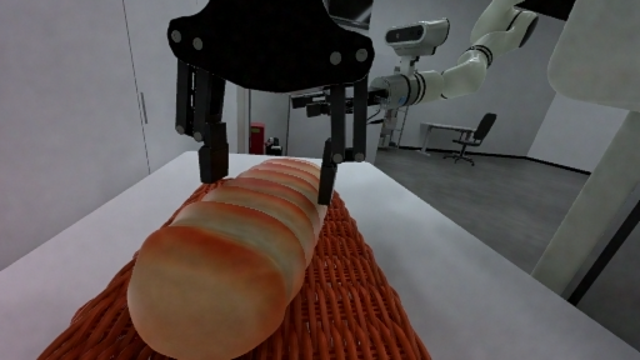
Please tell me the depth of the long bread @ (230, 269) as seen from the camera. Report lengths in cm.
6.3 cm
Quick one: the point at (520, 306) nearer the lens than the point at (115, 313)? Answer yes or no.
no
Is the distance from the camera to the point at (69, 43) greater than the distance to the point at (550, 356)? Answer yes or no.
yes
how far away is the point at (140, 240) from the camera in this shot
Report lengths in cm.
26.3 cm
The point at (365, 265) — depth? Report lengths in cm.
12.8 cm
